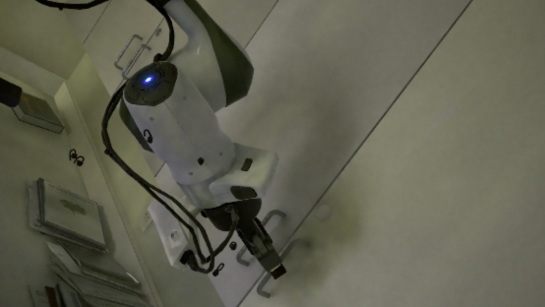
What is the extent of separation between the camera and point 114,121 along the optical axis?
2.354 meters

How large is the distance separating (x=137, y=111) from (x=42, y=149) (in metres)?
1.805

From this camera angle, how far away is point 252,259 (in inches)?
37.72

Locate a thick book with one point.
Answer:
[39,117]

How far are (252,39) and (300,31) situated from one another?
145 millimetres

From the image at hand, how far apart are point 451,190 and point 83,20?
1680 millimetres

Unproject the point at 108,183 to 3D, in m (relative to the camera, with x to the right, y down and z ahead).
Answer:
(-0.596, 0.109, 2.143)

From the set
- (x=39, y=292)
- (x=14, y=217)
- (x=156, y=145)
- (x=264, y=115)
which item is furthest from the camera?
(x=14, y=217)

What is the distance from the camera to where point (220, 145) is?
71.5 centimetres

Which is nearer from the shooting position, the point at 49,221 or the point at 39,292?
the point at 39,292

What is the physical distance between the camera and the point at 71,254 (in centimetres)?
163.4

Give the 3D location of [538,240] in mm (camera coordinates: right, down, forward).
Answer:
(287, 94, 643)

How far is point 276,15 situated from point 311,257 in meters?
0.543

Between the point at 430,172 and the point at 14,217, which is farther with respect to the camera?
the point at 14,217

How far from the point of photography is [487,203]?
2.308ft

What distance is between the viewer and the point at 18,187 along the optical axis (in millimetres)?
1913

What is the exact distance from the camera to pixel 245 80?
2.523ft

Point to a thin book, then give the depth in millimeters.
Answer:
(76,208), 1936 millimeters

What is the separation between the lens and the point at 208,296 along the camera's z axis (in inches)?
59.52
